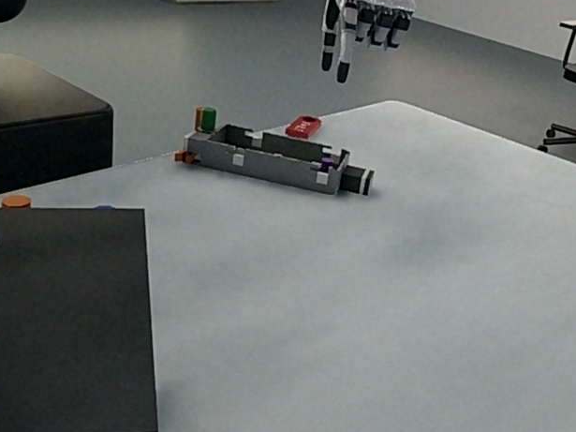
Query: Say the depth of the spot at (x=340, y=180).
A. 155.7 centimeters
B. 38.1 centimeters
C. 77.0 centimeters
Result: C
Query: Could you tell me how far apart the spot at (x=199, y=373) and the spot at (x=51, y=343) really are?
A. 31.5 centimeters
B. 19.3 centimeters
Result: B
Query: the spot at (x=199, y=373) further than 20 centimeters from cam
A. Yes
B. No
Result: A
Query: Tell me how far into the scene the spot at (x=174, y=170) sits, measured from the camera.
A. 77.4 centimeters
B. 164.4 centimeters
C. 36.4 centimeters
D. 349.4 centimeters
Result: A
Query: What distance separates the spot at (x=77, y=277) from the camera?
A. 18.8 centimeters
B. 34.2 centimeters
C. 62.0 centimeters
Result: B
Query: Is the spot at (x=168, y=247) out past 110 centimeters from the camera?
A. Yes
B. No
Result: B
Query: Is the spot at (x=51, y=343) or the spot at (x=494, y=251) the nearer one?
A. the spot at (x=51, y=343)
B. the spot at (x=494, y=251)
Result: A
